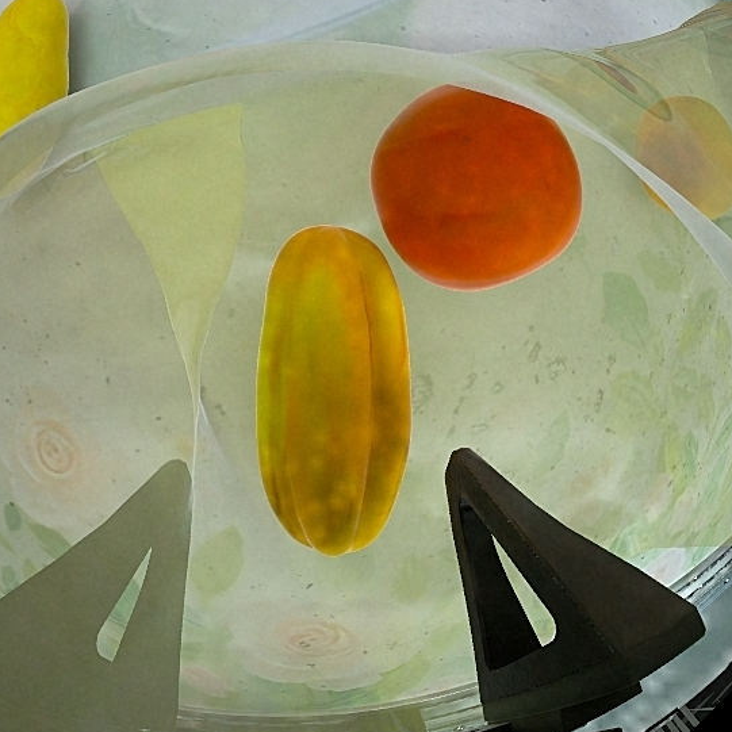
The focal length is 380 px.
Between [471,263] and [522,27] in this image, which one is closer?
[471,263]

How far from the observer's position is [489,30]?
13.3 centimetres

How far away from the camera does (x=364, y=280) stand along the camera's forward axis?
4.51 inches

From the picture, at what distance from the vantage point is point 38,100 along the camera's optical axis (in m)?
0.084

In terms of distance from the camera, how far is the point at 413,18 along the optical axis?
0.128 metres

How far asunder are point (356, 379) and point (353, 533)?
0.177ft

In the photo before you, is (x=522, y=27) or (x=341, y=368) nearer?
(x=341, y=368)

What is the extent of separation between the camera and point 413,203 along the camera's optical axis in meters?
0.096

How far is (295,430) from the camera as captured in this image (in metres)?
0.104

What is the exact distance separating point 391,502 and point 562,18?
0.268 meters

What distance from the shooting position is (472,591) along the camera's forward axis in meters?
0.085

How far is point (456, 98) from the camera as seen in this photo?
0.087m

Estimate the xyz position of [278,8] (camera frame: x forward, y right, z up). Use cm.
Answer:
(11.9, -3.7, 16.8)

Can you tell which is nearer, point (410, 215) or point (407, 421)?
point (410, 215)

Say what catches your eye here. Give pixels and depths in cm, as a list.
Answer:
- orange round fruit (520, 207): 8.5 cm
- yellow ridged long fruit (306, 399): 10.1 cm

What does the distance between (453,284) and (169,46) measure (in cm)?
17.1

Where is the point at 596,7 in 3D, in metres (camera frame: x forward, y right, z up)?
(0.134, 0.162, 0.220)

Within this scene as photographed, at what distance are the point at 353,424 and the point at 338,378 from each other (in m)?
0.014
